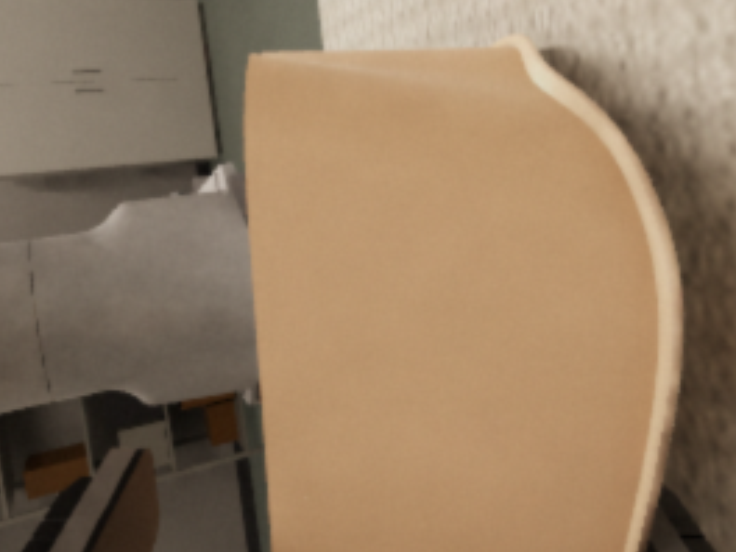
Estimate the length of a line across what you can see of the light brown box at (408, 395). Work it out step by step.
True size: about 6.1 cm
Edges: (262, 406), (679, 377)
Size in pixels = sqrt((679 - 262)^2 + (406 - 377)^2) = 418 px
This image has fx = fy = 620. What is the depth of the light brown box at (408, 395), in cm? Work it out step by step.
Depth = focal length * true size / size in pixels = 620 * 6.1 / 418 = 9.0 cm
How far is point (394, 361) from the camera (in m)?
0.092
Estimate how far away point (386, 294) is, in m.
0.088
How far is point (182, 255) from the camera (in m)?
0.410
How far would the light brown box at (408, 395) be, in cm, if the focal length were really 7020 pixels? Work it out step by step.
Depth = focal length * true size / size in pixels = 7020 * 6.1 / 418 = 102.4 cm
